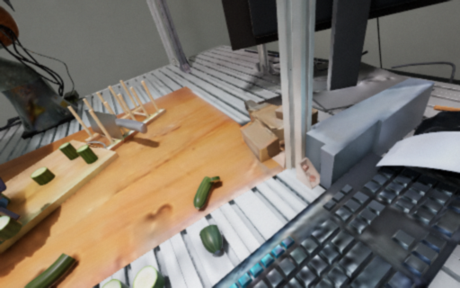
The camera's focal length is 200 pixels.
The brown box at (260,145) width, in millimeters? Just the number. Answer: 56
Which is nearer to the camera, would you say: the wooden dish rack at (147,121) or the green cucumber at (66,264)? Answer: green cucumber
How far is the green cucumber at (66,264) located from the brown box at (260,145), in millimeters? Just the number. Answer: 356
